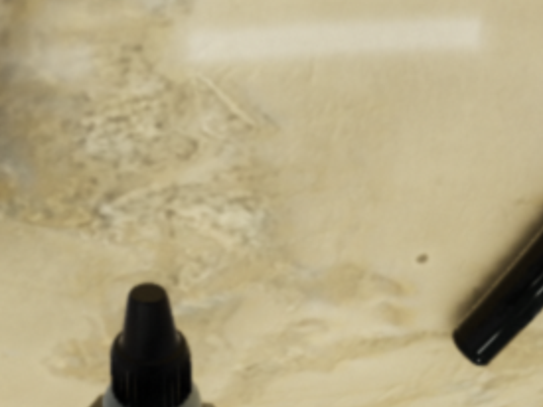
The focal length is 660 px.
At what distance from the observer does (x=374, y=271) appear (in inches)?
8.40

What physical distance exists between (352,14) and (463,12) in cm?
3.1

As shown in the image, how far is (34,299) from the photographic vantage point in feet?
0.67

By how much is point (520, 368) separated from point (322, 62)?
0.16 metres

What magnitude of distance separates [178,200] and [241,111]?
0.03m

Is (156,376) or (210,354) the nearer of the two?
(156,376)

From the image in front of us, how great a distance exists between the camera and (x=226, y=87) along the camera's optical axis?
17.3cm

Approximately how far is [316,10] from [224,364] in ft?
0.42

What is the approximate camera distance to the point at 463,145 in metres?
0.19

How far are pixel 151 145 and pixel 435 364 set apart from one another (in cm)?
13.9

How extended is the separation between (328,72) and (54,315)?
120mm

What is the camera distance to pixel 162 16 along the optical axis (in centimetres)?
16.0

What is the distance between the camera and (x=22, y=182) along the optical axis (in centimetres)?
18.1

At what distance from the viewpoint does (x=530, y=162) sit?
19.7 centimetres

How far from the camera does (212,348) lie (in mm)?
225

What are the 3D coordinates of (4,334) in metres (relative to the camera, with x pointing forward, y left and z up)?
(0.213, 0.092, -0.046)

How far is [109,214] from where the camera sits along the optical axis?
0.625 ft

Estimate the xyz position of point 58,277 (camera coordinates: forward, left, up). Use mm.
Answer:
(201, 68, -24)

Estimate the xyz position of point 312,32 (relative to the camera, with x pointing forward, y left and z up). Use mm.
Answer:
(167, -11, 44)
